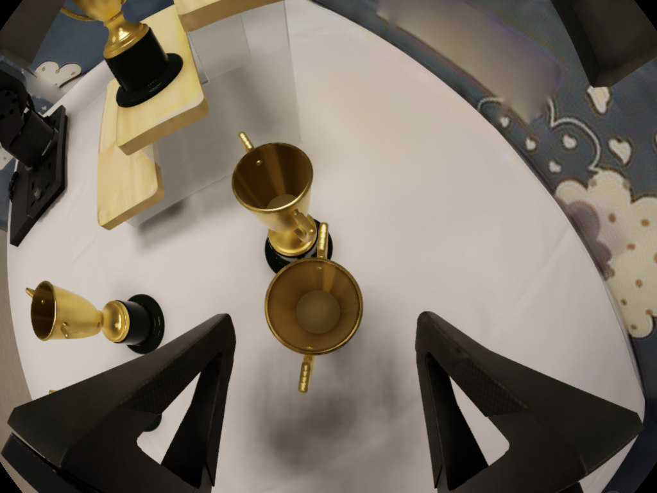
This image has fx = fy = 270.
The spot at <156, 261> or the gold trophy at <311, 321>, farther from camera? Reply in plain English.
In this photo, of the spot at <156, 261> and the gold trophy at <311, 321>, the more distant one is the spot at <156, 261>.
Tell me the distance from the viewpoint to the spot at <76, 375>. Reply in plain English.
The spot at <76, 375> is at a depth of 153 mm.
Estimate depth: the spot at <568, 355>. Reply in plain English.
Along the camera's viewing axis, the spot at <568, 355> is 158 mm out.
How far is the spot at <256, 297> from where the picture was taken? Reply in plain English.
The spot at <256, 297> lies at roughly 179 mm from the camera.
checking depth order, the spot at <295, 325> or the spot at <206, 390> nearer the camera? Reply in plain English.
Between the spot at <295, 325> and the spot at <206, 390>, the one that comes first in depth is the spot at <206, 390>.
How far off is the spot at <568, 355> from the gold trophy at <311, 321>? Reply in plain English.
The segment joining the gold trophy at <311, 321> and the spot at <568, 355> has a length of 231 mm.
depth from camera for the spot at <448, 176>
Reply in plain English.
The spot at <448, 176> sits 206 mm from the camera.
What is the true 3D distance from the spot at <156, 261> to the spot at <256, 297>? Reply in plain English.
The distance of the spot at <156, 261> from the spot at <256, 297> is about 92 mm.
